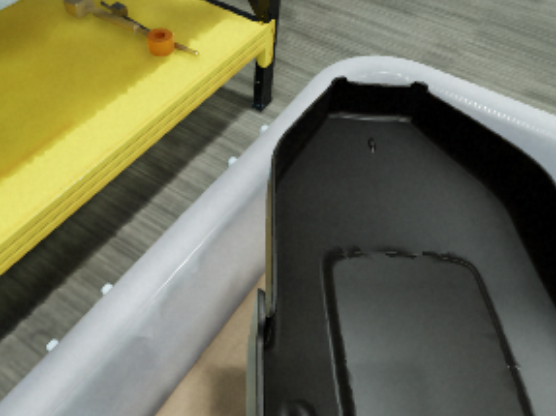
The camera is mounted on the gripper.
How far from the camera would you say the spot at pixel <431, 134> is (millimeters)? ~244 millimetres
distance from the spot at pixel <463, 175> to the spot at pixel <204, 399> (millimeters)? ~205 millimetres
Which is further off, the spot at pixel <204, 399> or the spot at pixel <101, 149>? the spot at pixel <101, 149>
